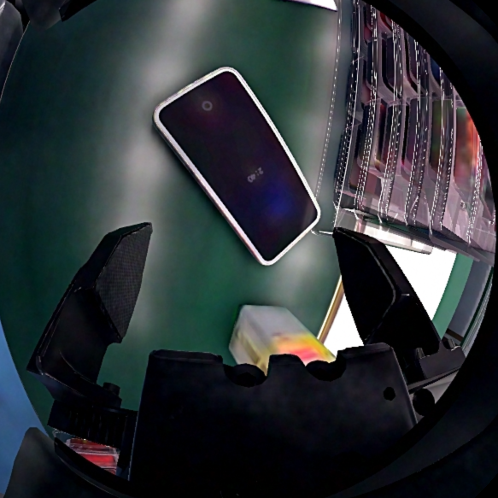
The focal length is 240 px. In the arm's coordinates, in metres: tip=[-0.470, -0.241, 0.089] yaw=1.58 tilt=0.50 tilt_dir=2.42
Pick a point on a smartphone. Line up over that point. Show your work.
Smartphone: pixel (223, 108)
Spot straight below the gripper: (199, 204)
Error right in the image ≈ 0.013 m
Error up in the image ≈ 0.073 m
Image right, in the arm's axes = (cos(yaw), sin(yaw)) = (cos(1.58), sin(1.58)) = (-0.009, 1.000)
Image up, in the arm's axes = (-sin(yaw), cos(yaw)) = (-1.000, -0.009)
Move = error right · image right + error up · image up = 0.013 · (-0.009, 1.000) + 0.073 · (-1.000, -0.009) = (-0.073, 0.012) m
New position = tip + move = (-0.470, -0.241) + (-0.073, 0.012) = (-0.543, -0.229) m
Length of the move = √((-0.073)² + 0.012²) = 0.074 m
Lined up before moving (within 0.02 m)? 0.074 ≥ 0.02, so no
